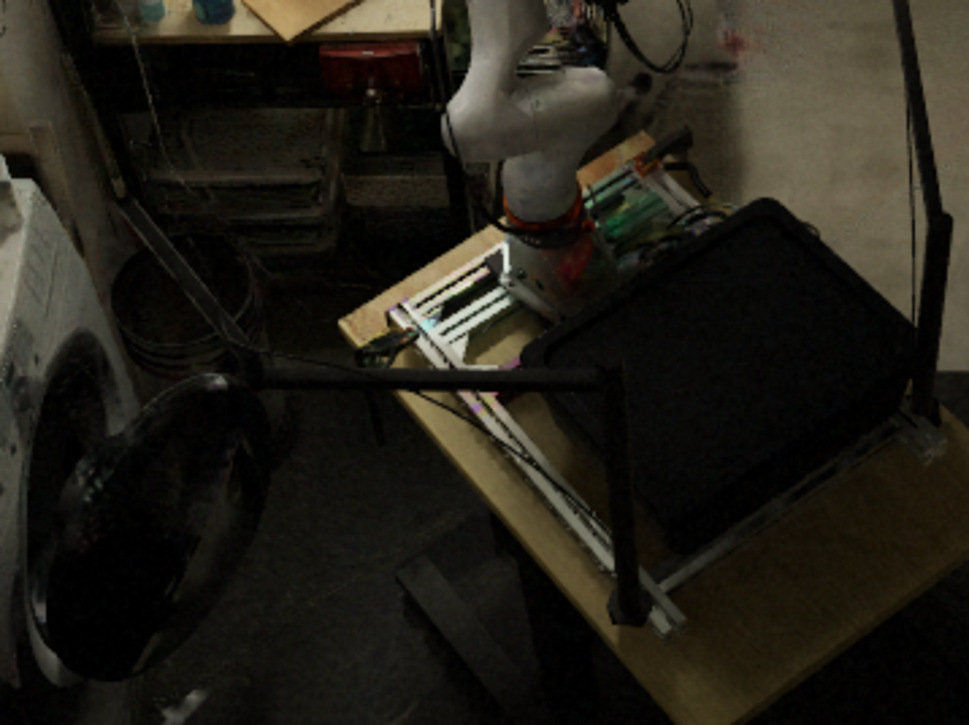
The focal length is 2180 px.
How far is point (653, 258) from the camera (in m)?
3.334
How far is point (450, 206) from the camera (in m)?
3.947
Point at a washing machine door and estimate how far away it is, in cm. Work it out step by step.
Pixel: (198, 472)
Endpoints: (78, 673), (227, 376)
Size in the image = √((227 − 78)² + (673 − 376)²) = 332 px
True size ≈ 50.4 cm
Distance from the camera = focal length × true size / size in the image = 2180 × 50.4 / 332 = 330.9 cm
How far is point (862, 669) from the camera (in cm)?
375.0
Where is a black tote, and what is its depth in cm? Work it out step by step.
Pixel: (780, 388)
Endpoints: (658, 259), (806, 475)
Size in the image = √((806 − 658)² + (475 − 259)²) = 262 px
True size ≈ 37.5 cm
Distance from the camera = focal length × true size / size in the image = 2180 × 37.5 / 262 = 312.0 cm
